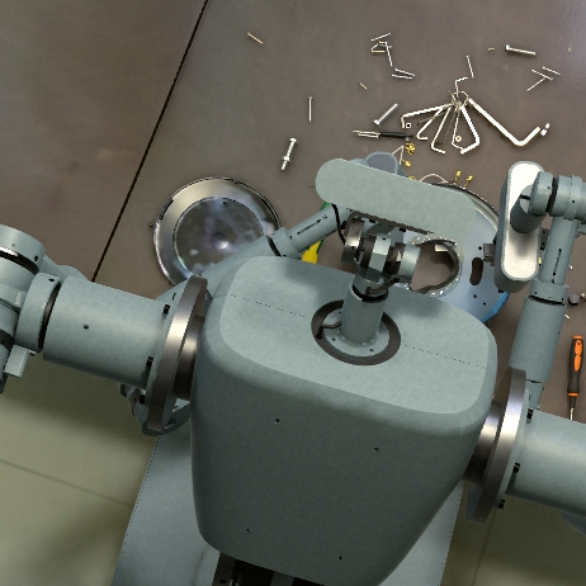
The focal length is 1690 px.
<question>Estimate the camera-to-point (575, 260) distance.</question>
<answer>2.60 m</answer>
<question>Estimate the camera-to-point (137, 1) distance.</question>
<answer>2.67 m</answer>
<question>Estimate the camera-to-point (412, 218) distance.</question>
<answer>1.60 m</answer>
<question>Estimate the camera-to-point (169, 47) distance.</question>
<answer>2.65 m</answer>
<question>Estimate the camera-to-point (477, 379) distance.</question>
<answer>1.68 m</answer>
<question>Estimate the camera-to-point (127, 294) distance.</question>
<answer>1.76 m</answer>
